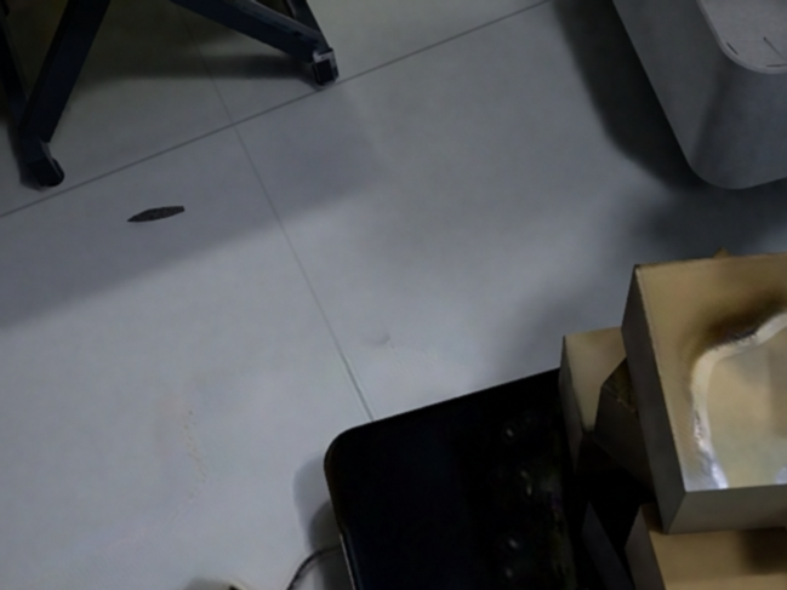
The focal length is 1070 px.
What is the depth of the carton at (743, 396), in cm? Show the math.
Real size ≈ 17.4 cm
Edges: (713, 258), (771, 526)
Size in the image = √((771 - 713)² + (526 - 258)²) = 274 px
Distance = focal length · real size / size in the image = 1070 · 17.4 / 274 = 67.9 cm
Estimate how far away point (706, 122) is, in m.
1.071
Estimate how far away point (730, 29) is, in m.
0.987
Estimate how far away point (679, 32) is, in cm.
107.0
